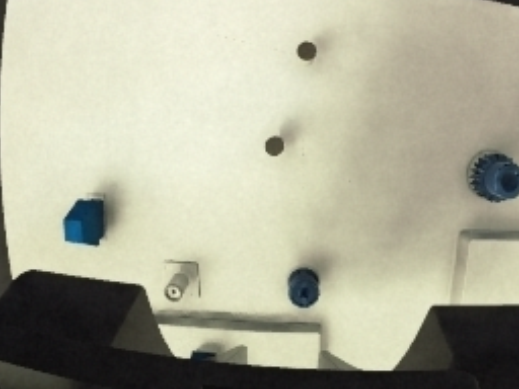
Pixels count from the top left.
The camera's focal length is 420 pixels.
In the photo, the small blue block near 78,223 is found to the left of the gripper.
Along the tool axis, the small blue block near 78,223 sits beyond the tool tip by 2.7 centimetres.
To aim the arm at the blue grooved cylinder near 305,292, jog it 0.8 centimetres to the right and 0.8 centimetres up.
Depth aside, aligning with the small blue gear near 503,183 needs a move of 10.0 centimetres to the right and 4.7 centimetres up.
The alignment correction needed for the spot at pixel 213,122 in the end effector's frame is 3.1 centimetres to the left and 7.1 centimetres up.
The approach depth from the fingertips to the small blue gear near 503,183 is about 5.5 centimetres.
